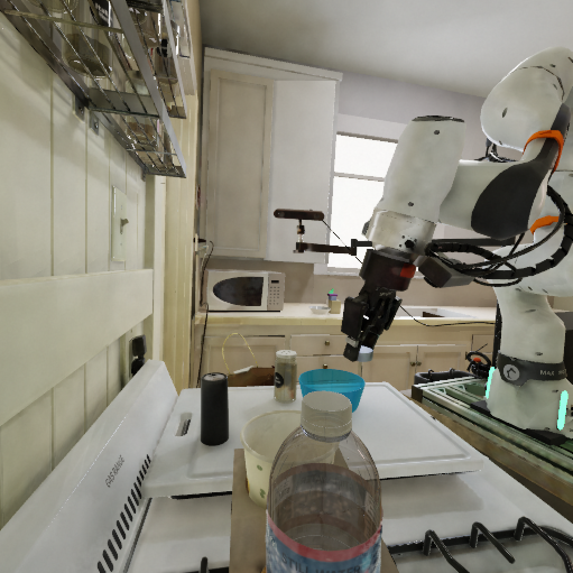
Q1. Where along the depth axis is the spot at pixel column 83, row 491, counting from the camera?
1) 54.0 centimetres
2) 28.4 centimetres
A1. 2)

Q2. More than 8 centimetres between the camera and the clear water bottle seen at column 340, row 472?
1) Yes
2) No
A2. 1)

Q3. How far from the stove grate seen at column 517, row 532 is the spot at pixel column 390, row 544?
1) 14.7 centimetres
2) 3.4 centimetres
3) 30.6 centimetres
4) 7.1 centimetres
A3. 1)

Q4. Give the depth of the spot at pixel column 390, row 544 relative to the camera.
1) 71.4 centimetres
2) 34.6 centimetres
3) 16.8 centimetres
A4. 2)

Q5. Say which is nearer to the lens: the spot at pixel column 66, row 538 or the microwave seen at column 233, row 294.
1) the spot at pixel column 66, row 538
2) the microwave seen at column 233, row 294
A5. 1)

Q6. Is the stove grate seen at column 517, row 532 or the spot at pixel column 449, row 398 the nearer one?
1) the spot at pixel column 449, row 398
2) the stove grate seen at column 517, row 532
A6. 2)

